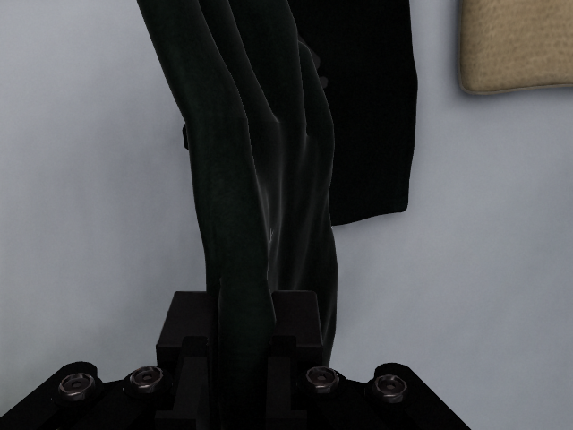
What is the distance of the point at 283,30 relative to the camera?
0.171 m

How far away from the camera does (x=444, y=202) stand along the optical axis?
0.291m

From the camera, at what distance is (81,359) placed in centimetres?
27.3

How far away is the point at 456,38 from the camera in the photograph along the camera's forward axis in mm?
275

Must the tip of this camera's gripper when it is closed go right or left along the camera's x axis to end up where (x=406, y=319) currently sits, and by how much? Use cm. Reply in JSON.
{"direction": "right", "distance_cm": 6.3}

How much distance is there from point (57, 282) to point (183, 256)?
51mm

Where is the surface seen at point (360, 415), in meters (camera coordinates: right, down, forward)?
(0.010, 0.027, 0.089)

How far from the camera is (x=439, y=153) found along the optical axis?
285 millimetres

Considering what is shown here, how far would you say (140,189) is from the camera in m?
0.262

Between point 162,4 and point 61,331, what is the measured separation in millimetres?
186

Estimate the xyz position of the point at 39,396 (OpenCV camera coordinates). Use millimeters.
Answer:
(-35, 26, 92)

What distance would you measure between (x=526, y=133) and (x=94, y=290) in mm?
200

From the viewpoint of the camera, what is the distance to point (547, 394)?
327mm

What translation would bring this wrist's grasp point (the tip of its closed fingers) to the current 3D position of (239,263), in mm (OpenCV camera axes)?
(-1, -11, -13)

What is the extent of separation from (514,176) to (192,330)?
0.740ft

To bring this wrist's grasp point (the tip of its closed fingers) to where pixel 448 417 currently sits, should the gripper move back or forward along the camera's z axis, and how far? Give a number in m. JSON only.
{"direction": "back", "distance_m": 0.039}

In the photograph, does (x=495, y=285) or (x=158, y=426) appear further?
(x=495, y=285)

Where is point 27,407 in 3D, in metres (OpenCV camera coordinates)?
(-0.036, 0.027, 0.090)

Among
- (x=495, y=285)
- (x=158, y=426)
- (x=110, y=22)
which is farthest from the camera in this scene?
(x=495, y=285)

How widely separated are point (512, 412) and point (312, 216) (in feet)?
0.651

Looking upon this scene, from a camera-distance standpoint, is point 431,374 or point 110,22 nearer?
point 110,22

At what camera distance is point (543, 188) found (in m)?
0.300

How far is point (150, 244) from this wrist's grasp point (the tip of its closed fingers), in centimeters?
14.8

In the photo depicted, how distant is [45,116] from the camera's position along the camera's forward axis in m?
0.249

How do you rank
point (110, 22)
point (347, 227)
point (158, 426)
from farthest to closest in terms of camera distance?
point (347, 227) → point (110, 22) → point (158, 426)

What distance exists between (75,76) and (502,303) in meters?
0.215

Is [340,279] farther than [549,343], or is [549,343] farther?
[549,343]
